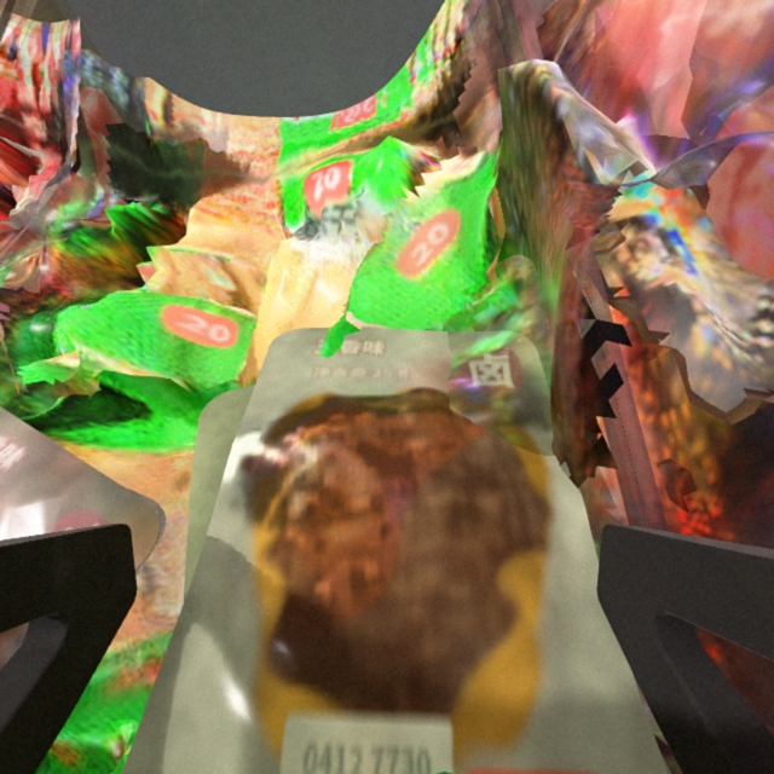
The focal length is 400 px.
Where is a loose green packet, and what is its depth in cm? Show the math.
Location: (410, 264)
Endpoints: (384, 214), (491, 264)
Span in pixels = sqrt((491 - 384)^2 + (264 - 214)^2) = 118 px
True span ≈ 3.5 cm
Distance = focal length * true span / span in pixels = 400 * 3.5 / 118 = 11.9 cm
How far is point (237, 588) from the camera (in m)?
0.071
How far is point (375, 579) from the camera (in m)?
0.069
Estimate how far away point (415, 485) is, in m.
0.080
